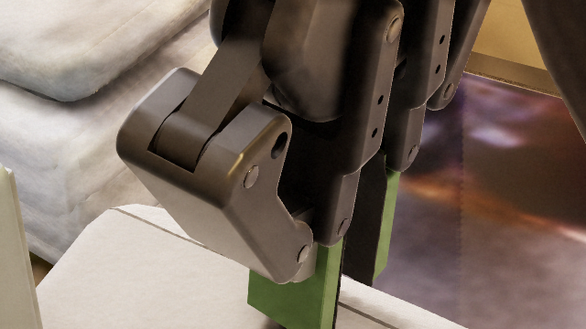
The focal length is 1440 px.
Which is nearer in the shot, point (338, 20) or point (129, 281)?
point (338, 20)

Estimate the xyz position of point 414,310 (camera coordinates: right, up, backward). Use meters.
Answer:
(0.035, -0.042, -0.411)

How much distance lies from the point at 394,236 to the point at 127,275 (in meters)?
0.137

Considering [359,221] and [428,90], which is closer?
[428,90]

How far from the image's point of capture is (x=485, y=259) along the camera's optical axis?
0.490 meters

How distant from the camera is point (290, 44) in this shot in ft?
0.902

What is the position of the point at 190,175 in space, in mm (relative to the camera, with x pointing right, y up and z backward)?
(-19, -2, -272)

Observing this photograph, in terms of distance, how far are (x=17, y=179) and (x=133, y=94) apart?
0.155 feet

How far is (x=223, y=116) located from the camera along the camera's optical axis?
27.5 centimetres

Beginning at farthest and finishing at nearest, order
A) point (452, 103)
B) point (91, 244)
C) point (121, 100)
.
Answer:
1. point (452, 103)
2. point (121, 100)
3. point (91, 244)

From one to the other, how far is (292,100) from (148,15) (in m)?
0.192

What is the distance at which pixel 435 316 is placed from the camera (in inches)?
16.37

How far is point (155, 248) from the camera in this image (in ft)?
1.311

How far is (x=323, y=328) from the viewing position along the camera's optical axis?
36.1cm

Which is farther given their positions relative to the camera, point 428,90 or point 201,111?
point 428,90

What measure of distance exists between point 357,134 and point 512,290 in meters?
0.185

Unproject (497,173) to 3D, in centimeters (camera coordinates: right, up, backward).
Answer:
(7.6, -0.3, -53.1)

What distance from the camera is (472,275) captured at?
1.585 feet

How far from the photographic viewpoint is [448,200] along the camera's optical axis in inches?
20.39

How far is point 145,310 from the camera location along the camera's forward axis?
1.251ft

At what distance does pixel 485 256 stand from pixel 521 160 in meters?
0.060

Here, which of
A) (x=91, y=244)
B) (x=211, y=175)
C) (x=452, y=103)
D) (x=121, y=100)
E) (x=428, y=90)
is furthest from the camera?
(x=452, y=103)
